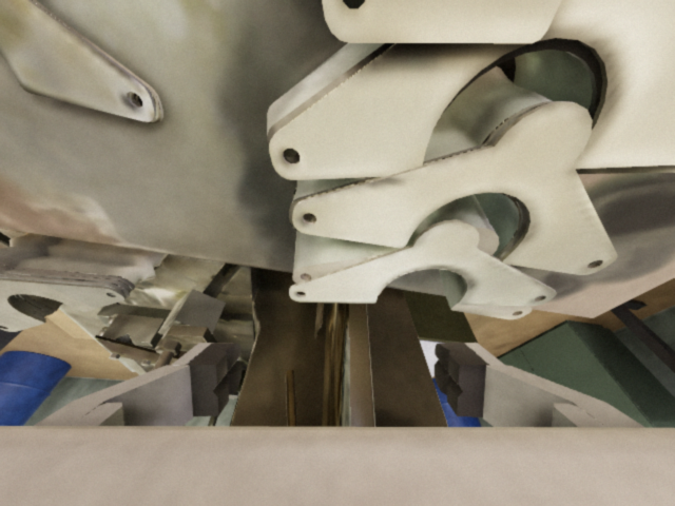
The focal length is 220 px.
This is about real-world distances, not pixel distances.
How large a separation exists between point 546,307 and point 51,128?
19.67 inches

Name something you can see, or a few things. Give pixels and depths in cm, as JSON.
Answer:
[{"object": "plate", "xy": [461, 246], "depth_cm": 13.0}]

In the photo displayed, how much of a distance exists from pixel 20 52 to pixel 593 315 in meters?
0.572

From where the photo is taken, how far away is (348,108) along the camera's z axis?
0.083m

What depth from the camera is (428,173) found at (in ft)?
0.327

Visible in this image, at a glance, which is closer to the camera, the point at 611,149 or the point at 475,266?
the point at 611,149

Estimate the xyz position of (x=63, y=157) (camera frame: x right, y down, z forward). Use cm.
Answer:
(-19.2, -6.7, 15.4)

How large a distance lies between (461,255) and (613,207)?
16.3 cm

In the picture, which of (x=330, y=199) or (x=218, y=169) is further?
(x=218, y=169)

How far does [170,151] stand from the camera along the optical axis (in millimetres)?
151

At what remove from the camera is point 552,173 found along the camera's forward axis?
3.88 inches

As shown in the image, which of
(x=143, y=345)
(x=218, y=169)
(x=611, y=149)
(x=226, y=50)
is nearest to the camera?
(x=611, y=149)

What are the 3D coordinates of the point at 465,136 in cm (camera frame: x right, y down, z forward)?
(6.0, -5.5, 10.3)

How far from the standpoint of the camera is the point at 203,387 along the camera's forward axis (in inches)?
2.78

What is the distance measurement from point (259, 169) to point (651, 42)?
0.590ft

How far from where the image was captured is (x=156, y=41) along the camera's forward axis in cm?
11.3

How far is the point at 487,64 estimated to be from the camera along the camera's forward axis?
2.91 inches

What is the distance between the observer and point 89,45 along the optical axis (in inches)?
4.30
